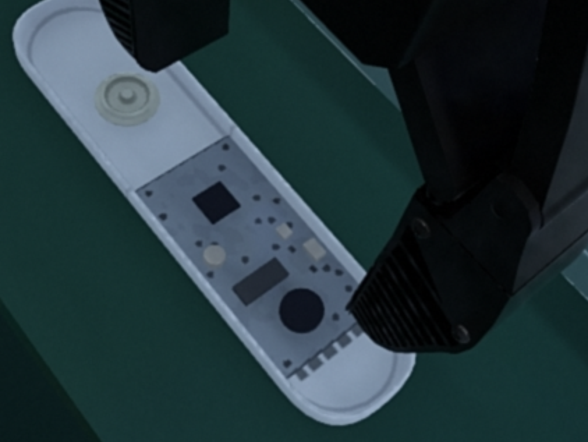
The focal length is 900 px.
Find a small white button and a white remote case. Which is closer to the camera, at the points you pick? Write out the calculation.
Small white button: pixel (142, 94), depth ≈ 25.9 cm
White remote case: pixel (353, 389), depth ≈ 22.7 cm
Compare the depths: 22.7 < 25.9
Closer to the camera: white remote case
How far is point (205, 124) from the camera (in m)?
0.259
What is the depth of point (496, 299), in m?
0.139
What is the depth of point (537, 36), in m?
0.137
